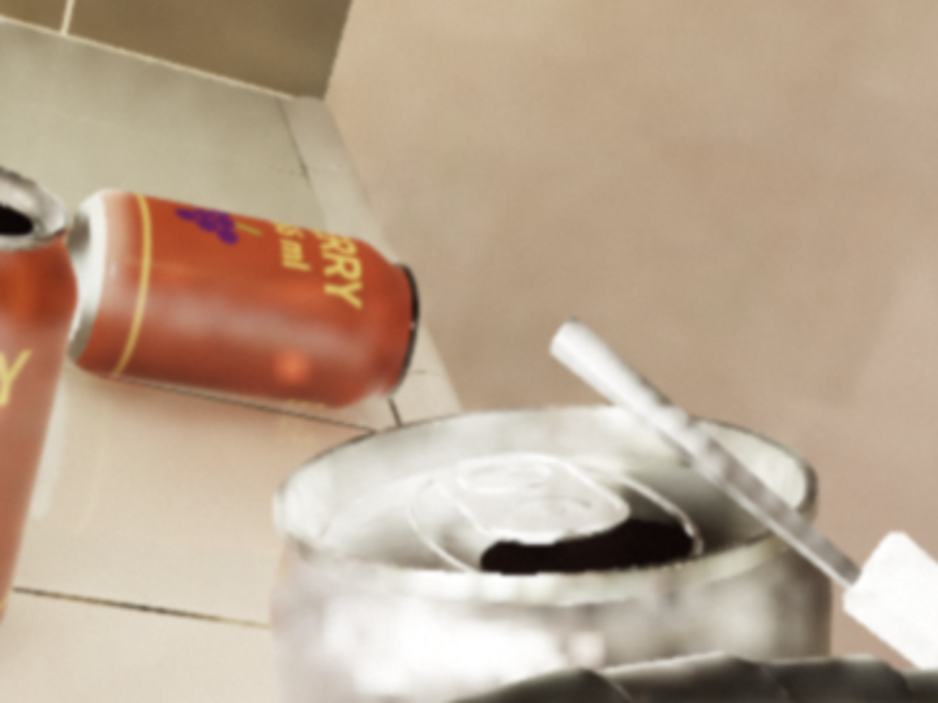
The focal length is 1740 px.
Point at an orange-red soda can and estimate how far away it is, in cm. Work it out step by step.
Location: (333, 302)
Edge pixels: (224, 393), (253, 217)
Apparent size = √((253 − 224)² + (393 − 217)²) = 178 px
Actual size ≈ 6.5 cm
Depth = focal length × actual size ÷ apparent size = 1740 × 6.5 ÷ 178 = 63.5 cm
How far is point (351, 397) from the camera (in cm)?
65.7
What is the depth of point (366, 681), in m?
0.156
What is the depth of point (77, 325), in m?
0.606
